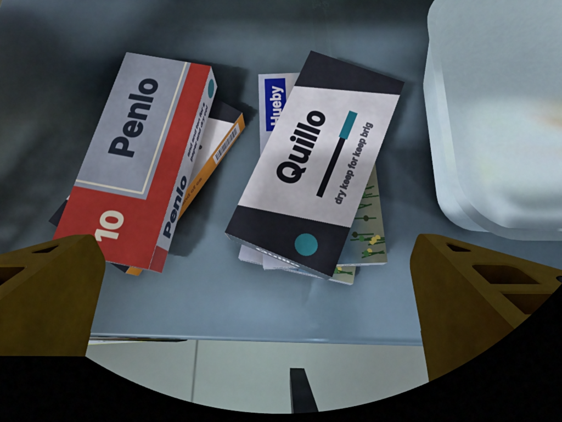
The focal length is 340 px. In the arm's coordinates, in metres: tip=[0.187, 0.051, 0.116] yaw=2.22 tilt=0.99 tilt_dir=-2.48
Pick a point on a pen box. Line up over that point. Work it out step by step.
Pen box: at (214, 145)
Spot straight below the gripper: (273, 283)
Offset right in the picture ≈ -0.047 m
Offset up in the picture ≈ 0.105 m
Picture right, in the arm's axes = (cos(yaw), sin(yaw)) = (cos(2.22), sin(2.22)) = (-0.605, 0.797)
Picture up, in the arm's axes = (-sin(yaw), cos(yaw)) = (-0.797, -0.605)
Move = offset right * picture right + offset up * picture up = -0.047 * (-0.605, 0.797) + 0.105 * (-0.797, -0.605) = (-0.055, -0.101) m
New position = tip + move = (0.187, 0.051) + (-0.055, -0.101) = (0.132, -0.050) m
Length of the move = sqrt((-0.055)^2 + (-0.101)^2) = 0.115 m
Lined up already (within 0.02 m)? 0.115 >= 0.02, so no
